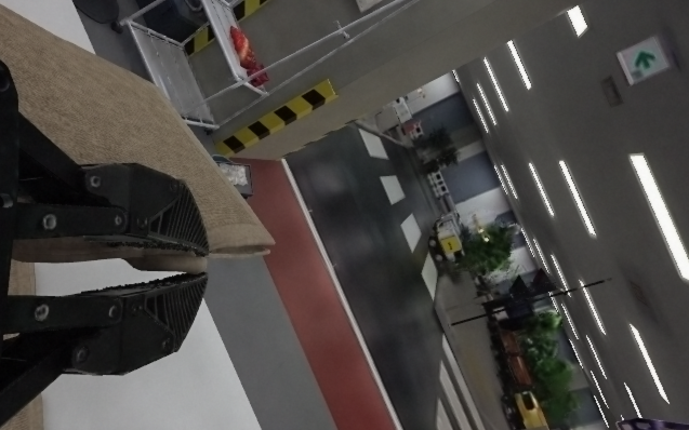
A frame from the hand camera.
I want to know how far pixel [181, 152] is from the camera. About 257 millimetres
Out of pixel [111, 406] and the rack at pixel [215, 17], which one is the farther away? The rack at pixel [215, 17]
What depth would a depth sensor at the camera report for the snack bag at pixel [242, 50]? About 1861 millimetres
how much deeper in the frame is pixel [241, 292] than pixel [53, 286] About 1540 millimetres
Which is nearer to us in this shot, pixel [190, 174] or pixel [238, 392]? Pixel [190, 174]
